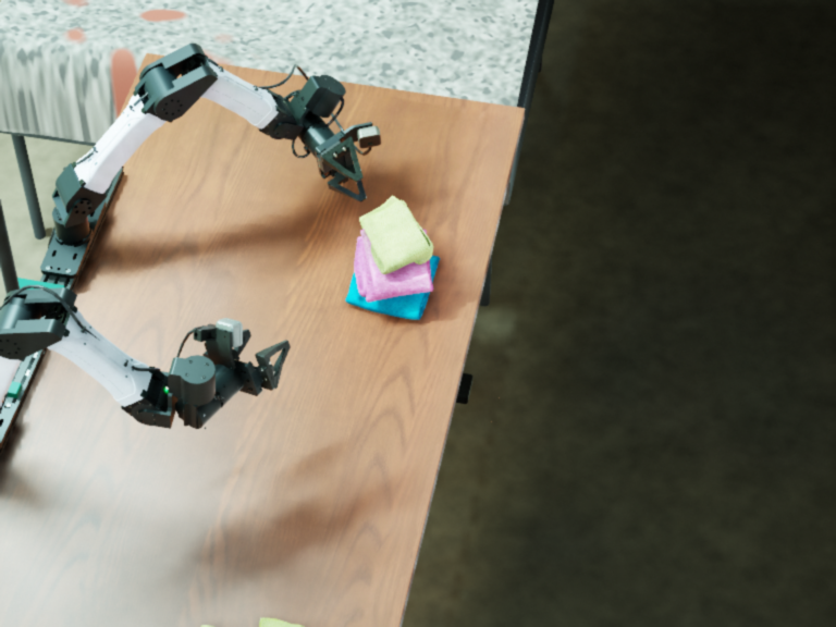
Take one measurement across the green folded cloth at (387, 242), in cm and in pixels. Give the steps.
Physical size ≈ 10.0 cm
Opposite edges: (372, 253), (417, 223)
Apparent size = √((417 - 372)² + (253 - 223)²) = 54 px
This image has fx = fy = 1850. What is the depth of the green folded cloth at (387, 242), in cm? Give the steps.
Distance = focal length · physical size / apparent size = 1850 · 10.0 / 54 = 342.6 cm
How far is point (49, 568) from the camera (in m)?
3.052
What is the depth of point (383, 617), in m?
2.995
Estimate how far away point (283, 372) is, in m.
3.315
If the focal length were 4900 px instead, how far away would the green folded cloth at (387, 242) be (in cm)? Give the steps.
Distance = focal length · physical size / apparent size = 4900 · 10.0 / 54 = 907.4 cm
